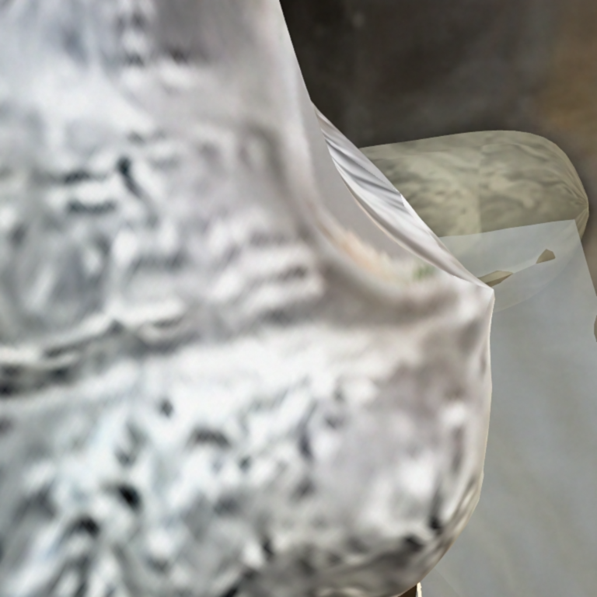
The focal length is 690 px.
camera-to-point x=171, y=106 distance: 10.8 centimetres
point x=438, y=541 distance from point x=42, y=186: 7.6 centimetres
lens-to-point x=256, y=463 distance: 9.3 centimetres
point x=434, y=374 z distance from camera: 9.9 centimetres
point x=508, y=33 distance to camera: 16.3 centimetres
